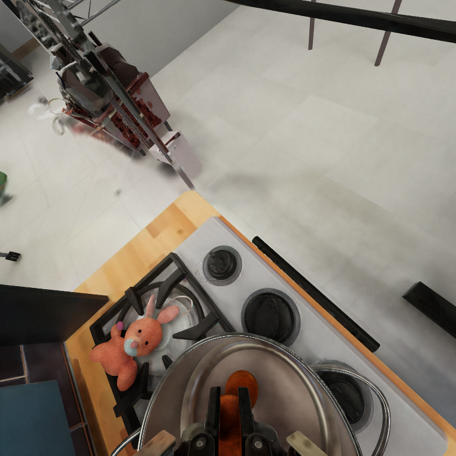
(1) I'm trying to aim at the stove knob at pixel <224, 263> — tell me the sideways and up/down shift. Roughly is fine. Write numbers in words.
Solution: left by zero centimetres; up by eight centimetres
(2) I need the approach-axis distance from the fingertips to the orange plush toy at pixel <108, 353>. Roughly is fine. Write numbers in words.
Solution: six centimetres
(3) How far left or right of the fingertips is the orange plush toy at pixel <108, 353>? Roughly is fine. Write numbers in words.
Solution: left by twelve centimetres
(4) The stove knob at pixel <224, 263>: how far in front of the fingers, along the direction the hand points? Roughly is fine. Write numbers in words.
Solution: nine centimetres
